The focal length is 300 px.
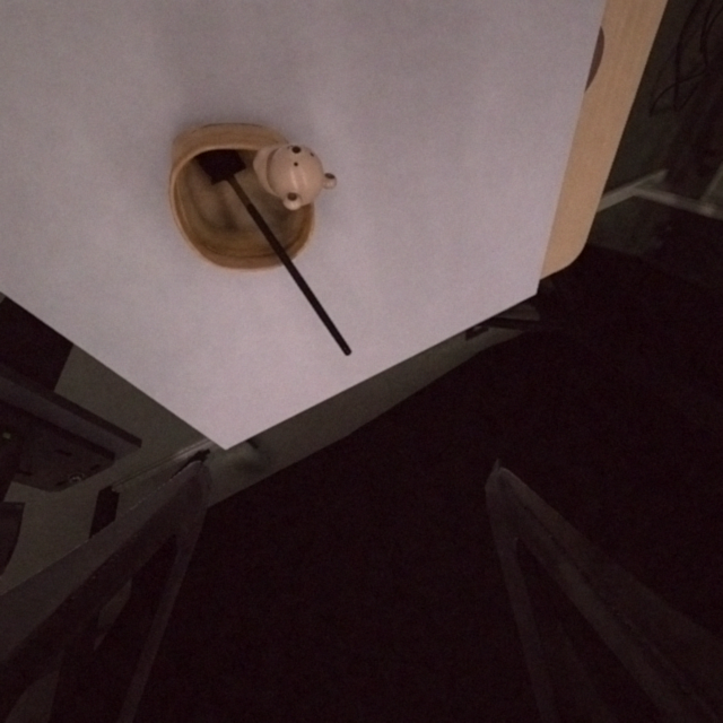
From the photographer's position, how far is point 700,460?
1268mm

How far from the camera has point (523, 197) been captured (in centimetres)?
32.8

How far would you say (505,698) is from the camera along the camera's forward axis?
3.535ft

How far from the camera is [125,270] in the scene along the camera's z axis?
0.230 m

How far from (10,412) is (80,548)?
0.293 metres

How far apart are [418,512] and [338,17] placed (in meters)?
1.684

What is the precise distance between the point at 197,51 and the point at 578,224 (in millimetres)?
470

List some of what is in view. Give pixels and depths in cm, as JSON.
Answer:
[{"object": "black eyebrow brush", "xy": [225, 164], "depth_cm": 18.9}]

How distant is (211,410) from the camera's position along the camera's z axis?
1.165 ft

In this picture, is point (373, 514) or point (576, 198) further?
point (373, 514)

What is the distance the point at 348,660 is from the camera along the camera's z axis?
1258 millimetres

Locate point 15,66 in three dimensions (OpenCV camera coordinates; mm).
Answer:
(-177, -151, 153)

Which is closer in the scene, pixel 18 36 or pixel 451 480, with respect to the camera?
pixel 18 36

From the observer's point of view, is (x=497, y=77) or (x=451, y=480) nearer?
(x=497, y=77)

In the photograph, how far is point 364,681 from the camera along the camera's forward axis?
1210 mm

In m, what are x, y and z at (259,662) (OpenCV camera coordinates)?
(-0.447, 1.317, 1.313)

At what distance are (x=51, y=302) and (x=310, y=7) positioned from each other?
0.265 m

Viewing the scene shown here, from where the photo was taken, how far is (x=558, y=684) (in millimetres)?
72
